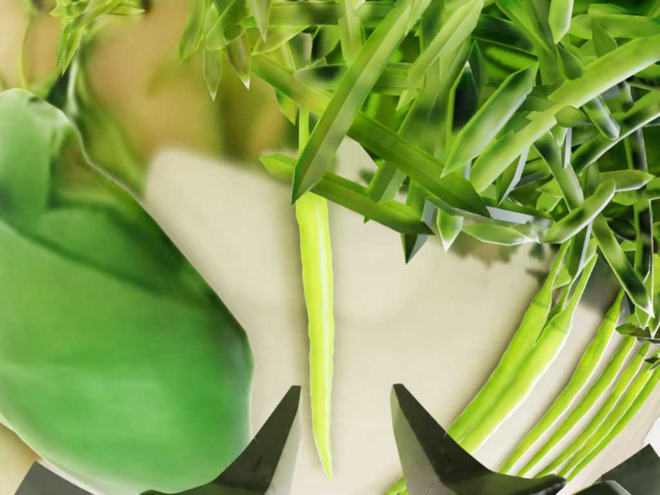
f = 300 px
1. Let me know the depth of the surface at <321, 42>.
Depth: 11.1 centimetres.
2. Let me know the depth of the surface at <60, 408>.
Depth: 11.9 centimetres.
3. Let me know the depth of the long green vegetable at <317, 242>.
Depth: 14.7 centimetres.
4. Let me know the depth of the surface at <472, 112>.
Depth: 8.9 centimetres.
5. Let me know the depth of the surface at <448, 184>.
Depth: 9.2 centimetres.
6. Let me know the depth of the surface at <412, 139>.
Depth: 9.9 centimetres.
